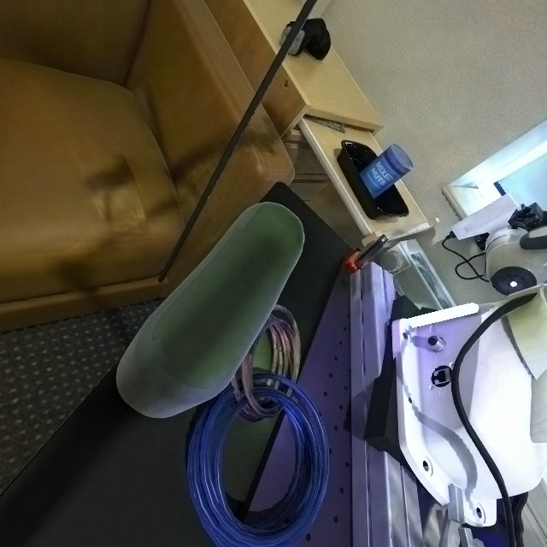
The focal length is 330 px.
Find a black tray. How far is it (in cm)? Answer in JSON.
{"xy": [394, 204], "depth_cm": 83.2}
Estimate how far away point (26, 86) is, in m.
0.682
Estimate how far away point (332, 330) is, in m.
0.430
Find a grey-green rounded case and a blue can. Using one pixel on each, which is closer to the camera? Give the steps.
Grey-green rounded case: at (254, 273), depth ≈ 23.2 cm
Blue can: at (390, 163), depth ≈ 72.4 cm
Compare the depths: 23.2 < 72.4
Closer to the camera: grey-green rounded case
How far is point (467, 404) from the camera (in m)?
0.300
